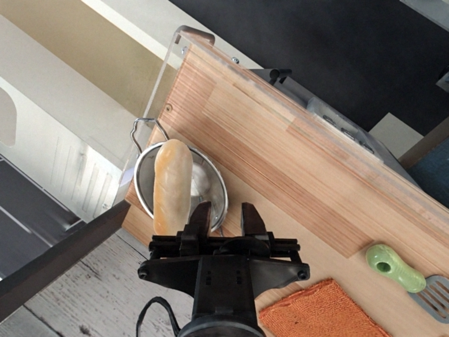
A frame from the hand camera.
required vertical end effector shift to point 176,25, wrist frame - up 7.7 inches
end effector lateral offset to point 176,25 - left 3.5 inches
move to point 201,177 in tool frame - left 0.9 inches, up 0.5 inches and forward 1.8 inches
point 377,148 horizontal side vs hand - right
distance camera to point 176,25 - 16.9 inches
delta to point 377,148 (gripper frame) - right 11.7 inches, down 0.9 inches and forward 10.4 inches
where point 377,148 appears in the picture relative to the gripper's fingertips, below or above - above
